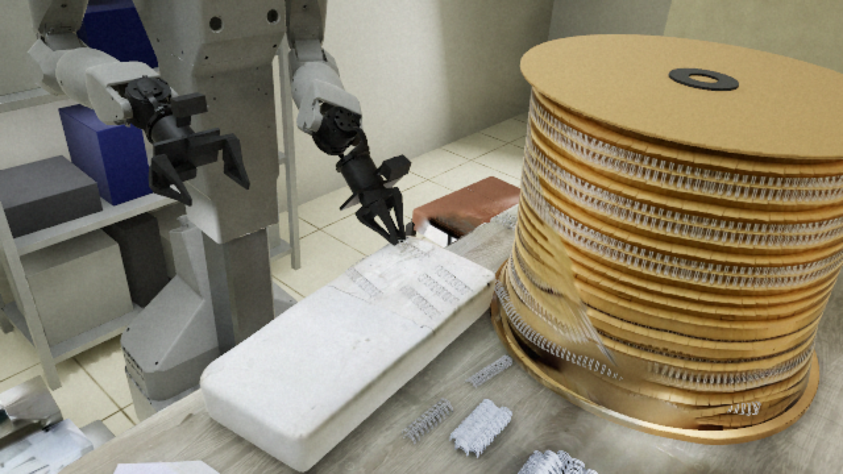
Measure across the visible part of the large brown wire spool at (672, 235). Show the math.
Physical size ≈ 60.6 cm
Edges: (648, 433), (696, 39)
Size in the image = √((696 - 648)² + (433 - 39)²) = 397 px
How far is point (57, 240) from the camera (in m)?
1.893
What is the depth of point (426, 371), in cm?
92.8
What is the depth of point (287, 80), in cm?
229.4
